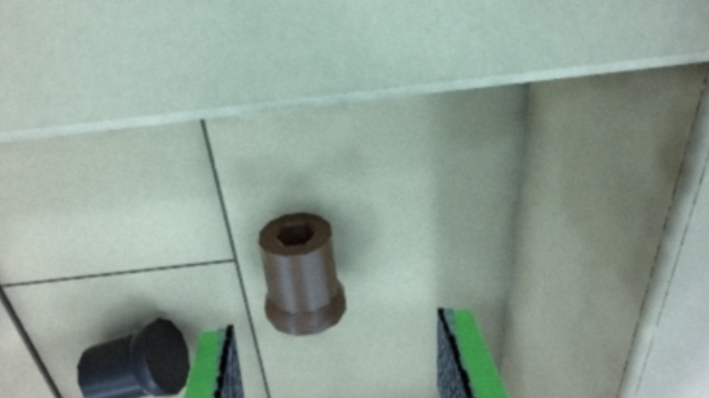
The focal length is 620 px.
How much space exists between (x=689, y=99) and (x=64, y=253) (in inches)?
9.08

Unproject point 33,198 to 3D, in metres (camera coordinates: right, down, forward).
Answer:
(-0.126, 0.000, 0.235)

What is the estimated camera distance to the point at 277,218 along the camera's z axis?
0.25 metres

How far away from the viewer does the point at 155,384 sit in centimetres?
25.6

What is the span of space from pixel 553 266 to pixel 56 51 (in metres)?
0.18

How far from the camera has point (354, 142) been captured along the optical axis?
231 millimetres

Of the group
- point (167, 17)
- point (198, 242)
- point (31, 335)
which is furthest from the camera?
point (31, 335)

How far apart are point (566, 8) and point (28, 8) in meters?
0.10

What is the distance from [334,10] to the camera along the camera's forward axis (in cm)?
11.3

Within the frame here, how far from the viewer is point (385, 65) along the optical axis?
0.11 meters

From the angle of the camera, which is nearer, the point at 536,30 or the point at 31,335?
the point at 536,30

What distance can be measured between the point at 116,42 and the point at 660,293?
136mm

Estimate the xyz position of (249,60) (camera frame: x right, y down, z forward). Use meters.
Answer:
(-0.019, -0.026, 0.113)

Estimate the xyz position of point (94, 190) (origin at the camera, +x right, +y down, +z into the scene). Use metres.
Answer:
(-0.101, -0.003, 0.236)

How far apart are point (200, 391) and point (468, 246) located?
16.1 centimetres

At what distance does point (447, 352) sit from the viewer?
144 mm

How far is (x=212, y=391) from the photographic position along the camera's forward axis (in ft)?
0.43

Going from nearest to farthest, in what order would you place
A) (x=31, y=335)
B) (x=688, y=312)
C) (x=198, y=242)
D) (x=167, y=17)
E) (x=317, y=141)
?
(x=167, y=17) → (x=688, y=312) → (x=317, y=141) → (x=198, y=242) → (x=31, y=335)

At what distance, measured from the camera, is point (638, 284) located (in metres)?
0.16

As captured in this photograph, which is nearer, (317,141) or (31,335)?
(317,141)

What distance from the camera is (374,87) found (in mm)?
114

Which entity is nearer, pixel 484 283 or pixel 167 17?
pixel 167 17

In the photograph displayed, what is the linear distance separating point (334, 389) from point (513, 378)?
88mm
